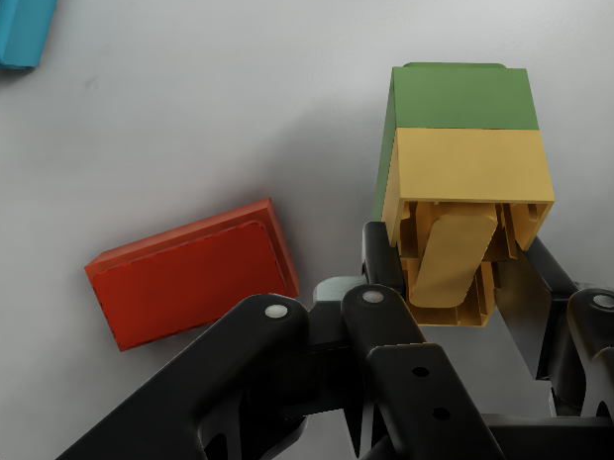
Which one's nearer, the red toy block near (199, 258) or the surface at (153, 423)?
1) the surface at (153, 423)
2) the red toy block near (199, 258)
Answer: 1) the surface at (153, 423)
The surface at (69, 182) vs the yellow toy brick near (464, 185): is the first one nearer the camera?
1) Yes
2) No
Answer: 2) No
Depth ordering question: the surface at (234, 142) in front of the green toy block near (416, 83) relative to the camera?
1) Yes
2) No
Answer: 2) No
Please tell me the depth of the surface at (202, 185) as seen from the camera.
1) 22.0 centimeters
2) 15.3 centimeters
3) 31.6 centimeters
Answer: 1) 22.0 centimeters
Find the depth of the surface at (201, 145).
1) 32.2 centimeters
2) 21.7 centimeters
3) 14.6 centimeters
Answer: 2) 21.7 centimeters
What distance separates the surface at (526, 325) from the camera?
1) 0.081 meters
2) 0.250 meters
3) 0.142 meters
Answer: 3) 0.142 meters
